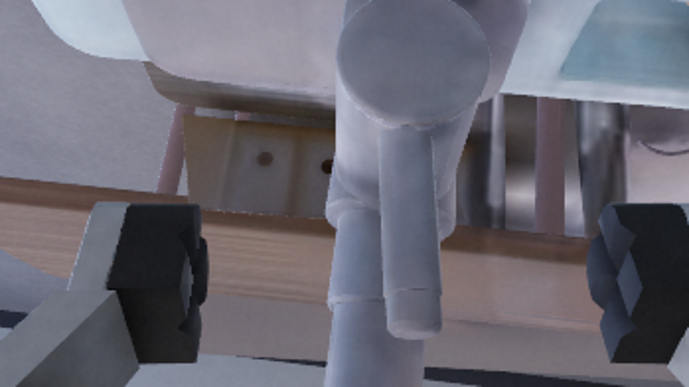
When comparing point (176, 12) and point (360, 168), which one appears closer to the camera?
point (360, 168)

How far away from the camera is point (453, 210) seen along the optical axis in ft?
0.537

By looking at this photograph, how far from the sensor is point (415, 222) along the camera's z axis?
0.117 meters

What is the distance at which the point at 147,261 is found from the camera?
10.5cm

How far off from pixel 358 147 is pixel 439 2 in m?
0.028

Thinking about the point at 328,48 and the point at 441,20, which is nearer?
the point at 441,20

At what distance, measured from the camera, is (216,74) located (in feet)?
0.642

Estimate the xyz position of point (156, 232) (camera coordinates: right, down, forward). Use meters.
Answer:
(-0.026, 0.005, 0.108)

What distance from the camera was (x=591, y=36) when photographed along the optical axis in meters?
0.205

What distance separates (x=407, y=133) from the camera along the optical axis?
0.401ft

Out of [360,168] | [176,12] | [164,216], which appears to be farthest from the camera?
[176,12]

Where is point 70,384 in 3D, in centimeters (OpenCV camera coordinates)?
(-3.4, 2.4, 10.0)

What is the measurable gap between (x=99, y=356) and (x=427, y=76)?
63mm

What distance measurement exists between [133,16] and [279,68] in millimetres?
36

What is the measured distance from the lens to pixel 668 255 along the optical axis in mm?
106

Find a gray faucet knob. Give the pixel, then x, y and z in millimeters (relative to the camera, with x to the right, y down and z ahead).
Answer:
(441, 64), at (15, -20, 124)

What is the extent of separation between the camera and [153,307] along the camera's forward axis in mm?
104

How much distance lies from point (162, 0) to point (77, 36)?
0.051 meters
